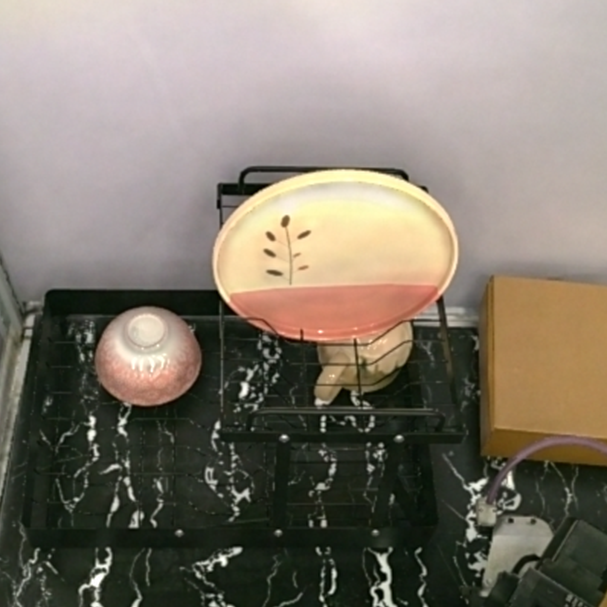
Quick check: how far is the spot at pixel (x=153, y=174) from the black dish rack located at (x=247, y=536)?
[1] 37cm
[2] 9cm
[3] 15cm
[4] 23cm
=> 1
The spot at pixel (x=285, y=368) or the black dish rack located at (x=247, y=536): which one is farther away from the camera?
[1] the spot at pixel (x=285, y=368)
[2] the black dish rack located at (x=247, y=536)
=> 1
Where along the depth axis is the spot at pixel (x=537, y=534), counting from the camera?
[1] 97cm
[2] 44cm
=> 1
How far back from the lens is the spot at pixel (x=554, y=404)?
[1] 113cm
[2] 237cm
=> 1
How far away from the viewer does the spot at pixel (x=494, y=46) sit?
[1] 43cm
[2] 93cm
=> 2
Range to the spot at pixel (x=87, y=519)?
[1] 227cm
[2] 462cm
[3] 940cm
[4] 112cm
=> 4
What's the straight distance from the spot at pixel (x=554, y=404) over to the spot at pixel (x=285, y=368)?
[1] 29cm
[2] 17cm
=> 1
